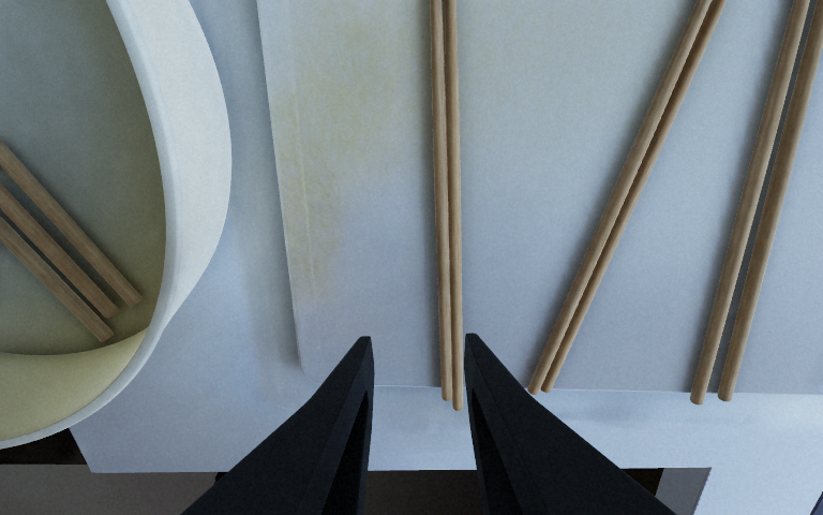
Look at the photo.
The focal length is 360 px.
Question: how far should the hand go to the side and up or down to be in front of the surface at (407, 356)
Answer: 4 millimeters to the left, then 90 millimeters down

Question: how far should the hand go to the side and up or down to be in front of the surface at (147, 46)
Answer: 80 millimeters to the left, then 77 millimeters up

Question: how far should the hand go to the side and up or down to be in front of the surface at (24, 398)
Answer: 200 millimeters to the left, then 79 millimeters down

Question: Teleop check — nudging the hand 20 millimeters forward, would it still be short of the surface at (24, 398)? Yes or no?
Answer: yes

